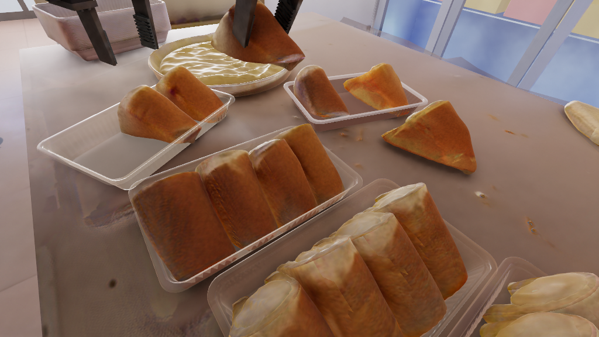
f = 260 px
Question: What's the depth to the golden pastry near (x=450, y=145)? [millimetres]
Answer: around 332 mm

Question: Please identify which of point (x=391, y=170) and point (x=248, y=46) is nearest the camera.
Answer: point (x=248, y=46)

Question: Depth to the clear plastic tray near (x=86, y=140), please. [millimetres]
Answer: around 334 mm

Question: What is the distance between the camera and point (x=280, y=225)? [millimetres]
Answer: around 259 mm

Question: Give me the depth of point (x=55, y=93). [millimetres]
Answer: around 433 mm

